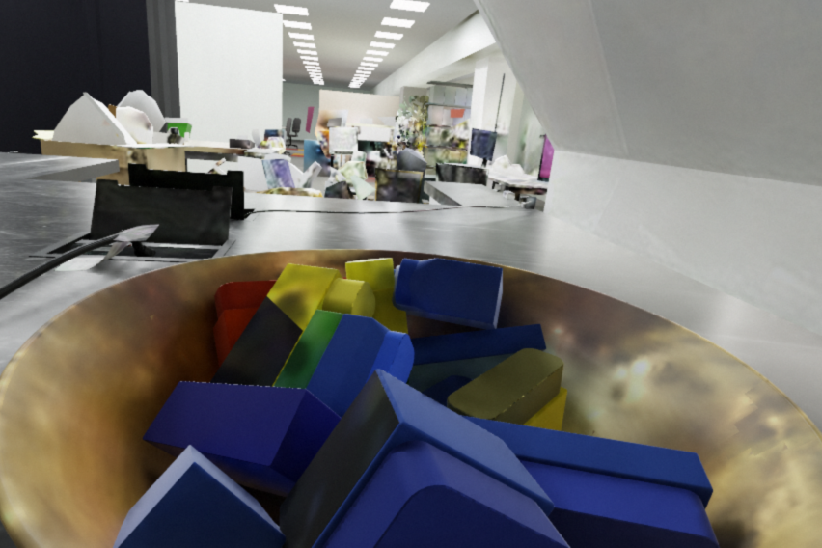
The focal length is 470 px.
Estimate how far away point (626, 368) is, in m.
0.304
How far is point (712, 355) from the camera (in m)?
0.265
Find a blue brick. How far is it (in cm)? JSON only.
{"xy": [478, 285], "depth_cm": 26.1}
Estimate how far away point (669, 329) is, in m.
0.297
